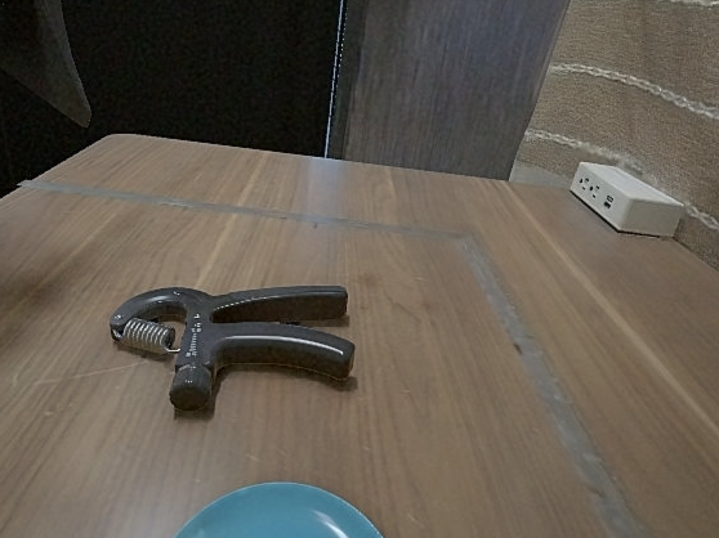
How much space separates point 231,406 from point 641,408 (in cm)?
25.9

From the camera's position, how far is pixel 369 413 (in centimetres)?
28.9

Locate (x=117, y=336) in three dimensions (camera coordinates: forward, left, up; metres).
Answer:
(0.297, 0.149, -0.041)

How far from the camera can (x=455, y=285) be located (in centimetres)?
43.3

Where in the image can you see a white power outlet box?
(625, 192)

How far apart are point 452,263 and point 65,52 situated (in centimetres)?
35.3

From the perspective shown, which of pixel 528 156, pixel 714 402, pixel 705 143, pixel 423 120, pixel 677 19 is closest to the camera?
pixel 714 402

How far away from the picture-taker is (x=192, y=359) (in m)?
0.27

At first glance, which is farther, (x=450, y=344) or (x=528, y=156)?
(x=528, y=156)

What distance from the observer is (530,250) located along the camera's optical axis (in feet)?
1.71

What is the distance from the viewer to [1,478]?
0.22 meters

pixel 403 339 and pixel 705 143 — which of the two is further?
pixel 705 143

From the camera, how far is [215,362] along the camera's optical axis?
284mm

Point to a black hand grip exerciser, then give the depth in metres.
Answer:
(231,327), 0.301 metres

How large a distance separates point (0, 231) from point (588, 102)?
772 millimetres

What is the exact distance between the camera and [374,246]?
47.5 cm

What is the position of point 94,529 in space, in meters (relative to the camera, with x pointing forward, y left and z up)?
(0.209, 0.112, -0.109)

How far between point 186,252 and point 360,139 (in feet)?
5.13

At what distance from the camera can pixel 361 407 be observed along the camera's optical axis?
29.2 centimetres
